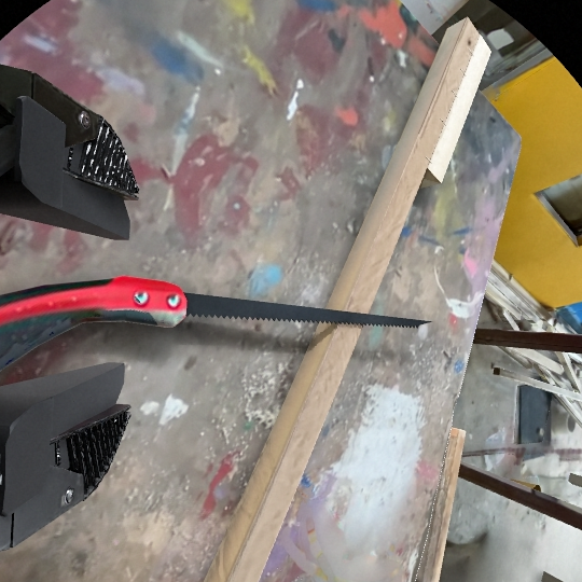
In which lateral direction, left or right, does the red handled pruning saw at (x=22, y=316) sit relative to the gripper?
Options: left | right
left
how far ahead of the gripper tips is the long brown wooden strip at (x=283, y=443) along its axis
Options: 7.1 centimetres | 12.2 centimetres
12.2 centimetres
In the end effector's frame, what's the up/down move from the current aim to the long brown wooden strip at (x=283, y=443)?
Options: up: 10.5 centimetres | down: 10.5 centimetres
down: 10.5 centimetres
Please report the distance between the lens and the red handled pruning saw at (x=22, y=316).
Options: 22.2 centimetres | 34.5 centimetres
22.2 centimetres
Would you say pixel (x=446, y=279) is less than 70 centimetres from the gripper's fingertips?
Options: Yes | No
Yes
